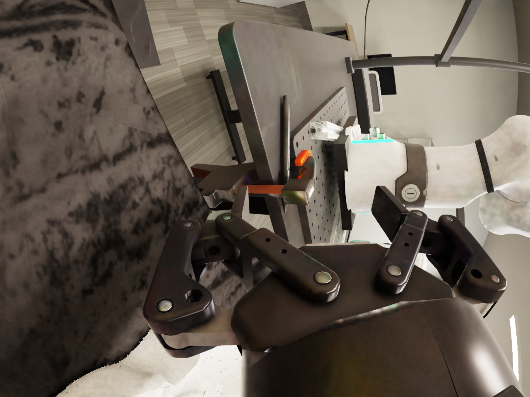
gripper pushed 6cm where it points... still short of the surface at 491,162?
Yep
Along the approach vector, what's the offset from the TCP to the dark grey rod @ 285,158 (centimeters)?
11.7cm in the pointing direction.
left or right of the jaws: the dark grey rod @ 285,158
For the dark grey rod @ 285,158, it's left.
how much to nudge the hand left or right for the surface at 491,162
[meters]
Roughly 0.319m to the right.
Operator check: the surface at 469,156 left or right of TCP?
Right, that's it.
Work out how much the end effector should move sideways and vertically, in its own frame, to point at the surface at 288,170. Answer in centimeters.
In the gripper frame, pointing the fingers straight at the surface at 288,170 calls for a shift of 0.7cm to the left and 2.8cm down.
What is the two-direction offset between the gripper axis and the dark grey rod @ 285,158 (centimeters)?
Move the gripper 1.1cm to the left and 1.5cm down.
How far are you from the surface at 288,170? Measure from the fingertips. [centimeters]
My estimate: 11.6cm.
